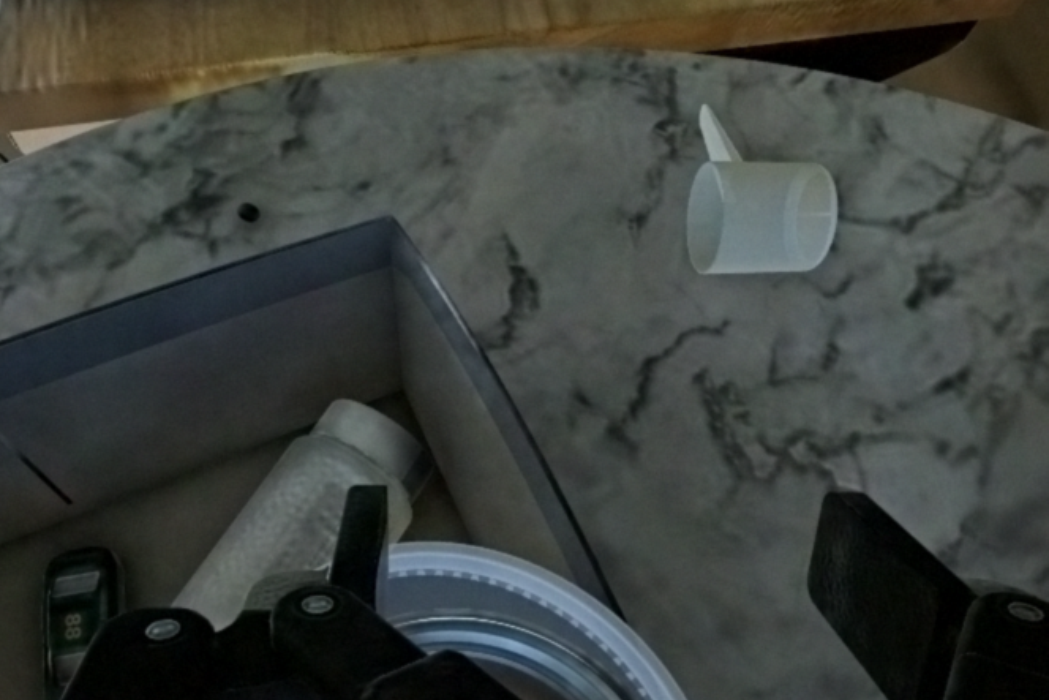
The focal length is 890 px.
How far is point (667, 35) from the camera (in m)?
0.508
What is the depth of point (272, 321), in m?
0.285
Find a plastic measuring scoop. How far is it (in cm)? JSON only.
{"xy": [755, 199], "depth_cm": 35.5}
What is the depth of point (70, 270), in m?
0.387
